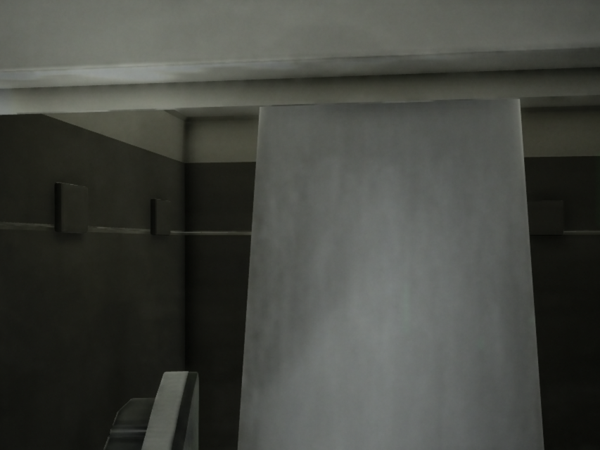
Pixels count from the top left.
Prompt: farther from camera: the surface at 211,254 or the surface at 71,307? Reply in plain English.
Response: The surface at 211,254.

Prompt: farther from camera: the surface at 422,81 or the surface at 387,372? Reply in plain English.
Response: The surface at 387,372.

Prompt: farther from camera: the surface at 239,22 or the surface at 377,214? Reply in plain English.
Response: The surface at 377,214.

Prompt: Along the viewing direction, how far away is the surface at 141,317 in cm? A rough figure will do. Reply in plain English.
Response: Roughly 34 cm from the viewpoint.

